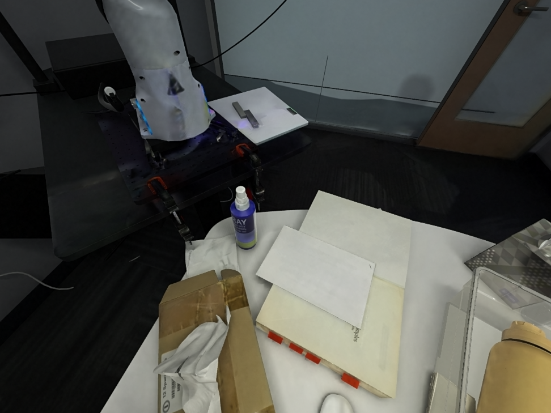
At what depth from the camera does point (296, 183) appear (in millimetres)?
1722

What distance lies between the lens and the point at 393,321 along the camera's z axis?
389 millimetres

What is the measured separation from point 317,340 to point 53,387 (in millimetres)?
1243

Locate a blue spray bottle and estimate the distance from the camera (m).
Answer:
[242,232], 0.456 m

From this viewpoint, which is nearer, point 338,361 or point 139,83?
point 338,361

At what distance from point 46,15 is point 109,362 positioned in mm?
1490

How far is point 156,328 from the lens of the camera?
40.4 centimetres

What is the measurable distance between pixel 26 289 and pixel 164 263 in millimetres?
596

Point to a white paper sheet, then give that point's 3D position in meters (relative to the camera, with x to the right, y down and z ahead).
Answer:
(316, 282), at (0.083, 0.154, 0.430)

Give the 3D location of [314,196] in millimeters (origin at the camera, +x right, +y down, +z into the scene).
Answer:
(297, -74, 1631)

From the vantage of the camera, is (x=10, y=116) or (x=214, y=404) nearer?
(x=214, y=404)

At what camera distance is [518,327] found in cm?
37.9

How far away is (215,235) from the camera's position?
54.2 cm

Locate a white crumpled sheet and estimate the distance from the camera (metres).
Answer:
[201,409], 0.275 metres

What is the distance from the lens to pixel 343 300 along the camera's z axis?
408mm

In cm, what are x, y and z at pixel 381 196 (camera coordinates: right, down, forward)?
(82.0, -7.5, 165.7)

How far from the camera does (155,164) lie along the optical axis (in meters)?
0.461

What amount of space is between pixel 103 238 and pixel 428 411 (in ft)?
2.008

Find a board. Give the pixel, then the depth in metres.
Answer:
[262,104], 0.694 metres

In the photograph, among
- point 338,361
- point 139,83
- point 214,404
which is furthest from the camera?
point 139,83

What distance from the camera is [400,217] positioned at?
53.1 cm
